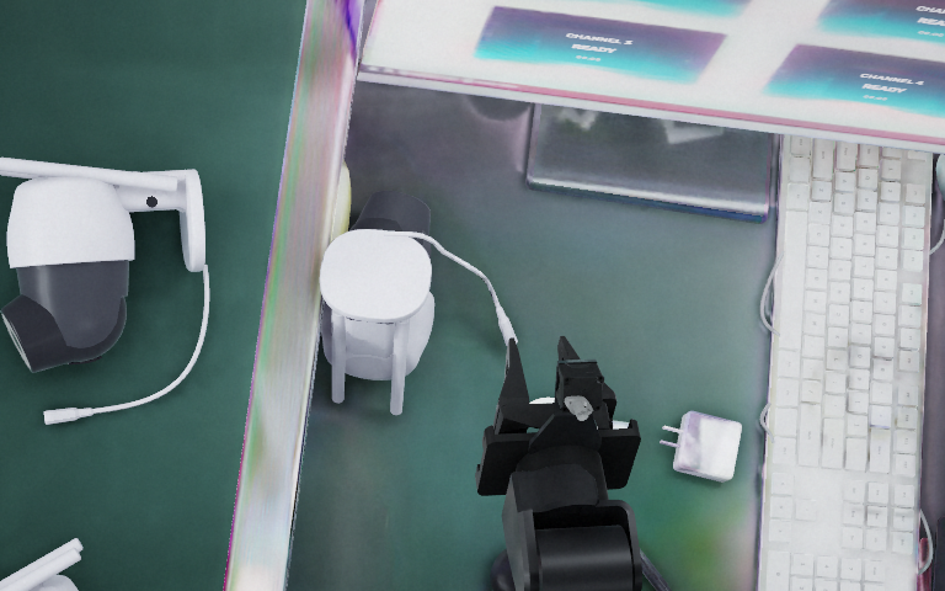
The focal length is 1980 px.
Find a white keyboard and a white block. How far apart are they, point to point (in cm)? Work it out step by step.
White keyboard: pixel (820, 403), depth ≈ 159.2 cm
White block: pixel (695, 450), depth ≈ 156.0 cm
Offset across the image ≈ 10.9 cm
Depth offset = 159.2 - 156.0 = 3.2 cm
Straight-line distance = sqrt(offset across the image^2 + depth offset^2) = sqrt(10.9^2 + 3.2^2) = 11.4 cm
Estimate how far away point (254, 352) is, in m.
1.43
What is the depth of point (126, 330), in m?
1.42
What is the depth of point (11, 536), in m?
1.37
